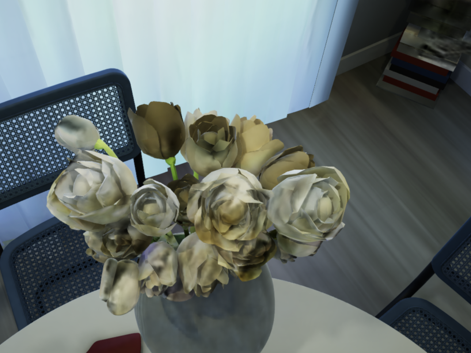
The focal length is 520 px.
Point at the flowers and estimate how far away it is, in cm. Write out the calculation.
Pixel: (286, 198)
Endpoints: (62, 222), (327, 166)
Apparent size = sqrt((327 - 62)**2 + (222 - 166)**2) = 271 px
Real size ~ 20.1 cm
Depth = focal length * real size / apparent size = 520 * 20.1 / 271 = 38.6 cm
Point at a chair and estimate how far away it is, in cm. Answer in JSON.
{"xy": [130, 149], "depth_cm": 133.8}
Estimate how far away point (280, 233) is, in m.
0.401
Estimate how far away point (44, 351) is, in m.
0.932
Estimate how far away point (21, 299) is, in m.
1.296
